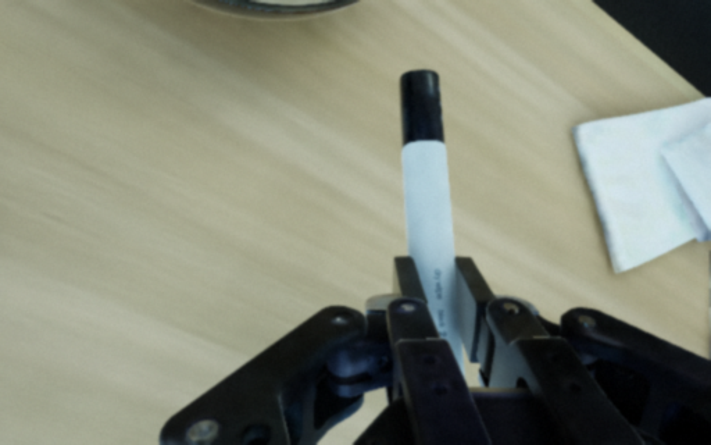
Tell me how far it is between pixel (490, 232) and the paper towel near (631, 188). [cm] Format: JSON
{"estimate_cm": 13.5}
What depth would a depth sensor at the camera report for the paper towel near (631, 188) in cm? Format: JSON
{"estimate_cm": 35.0}
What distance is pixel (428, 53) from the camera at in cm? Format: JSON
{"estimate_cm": 31.0}
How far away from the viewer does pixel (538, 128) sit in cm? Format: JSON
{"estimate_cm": 33.8}
